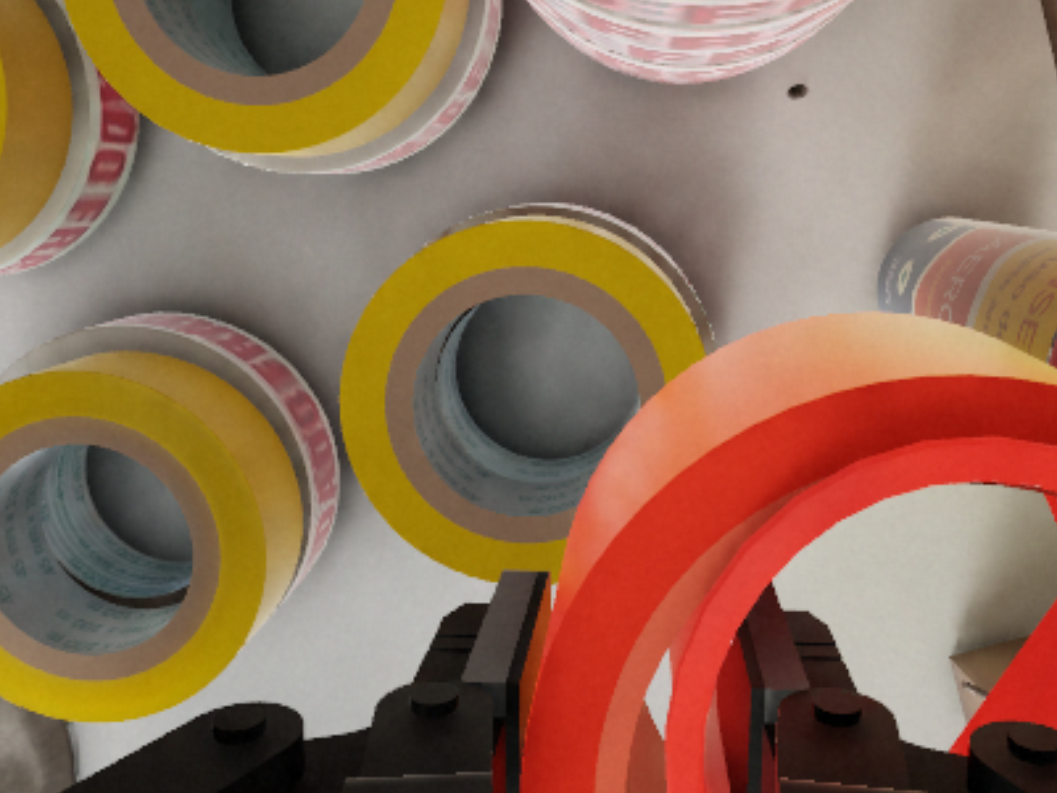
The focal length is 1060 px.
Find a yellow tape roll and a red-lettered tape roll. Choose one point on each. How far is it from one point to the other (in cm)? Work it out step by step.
Yellow tape roll: pixel (191, 436), depth ≈ 36.9 cm
Red-lettered tape roll: pixel (217, 346), depth ≈ 41.2 cm
Offset across the image ≈ 3.1 cm
Depth offset = 41.2 - 36.9 = 4.3 cm
Total distance = sqrt(offset across the image^2 + depth offset^2) = sqrt(3.1^2 + 4.3^2) = 5.3 cm
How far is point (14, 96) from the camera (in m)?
0.36
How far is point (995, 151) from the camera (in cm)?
43.3
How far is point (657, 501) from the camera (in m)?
0.12
